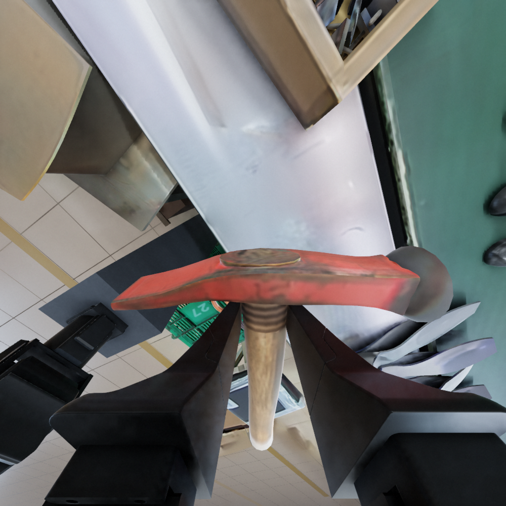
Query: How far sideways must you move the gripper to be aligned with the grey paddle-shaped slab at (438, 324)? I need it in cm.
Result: 29 to the right
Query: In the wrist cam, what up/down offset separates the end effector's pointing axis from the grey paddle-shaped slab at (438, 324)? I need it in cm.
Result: 13 down
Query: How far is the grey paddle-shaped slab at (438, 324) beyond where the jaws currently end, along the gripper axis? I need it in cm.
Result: 10
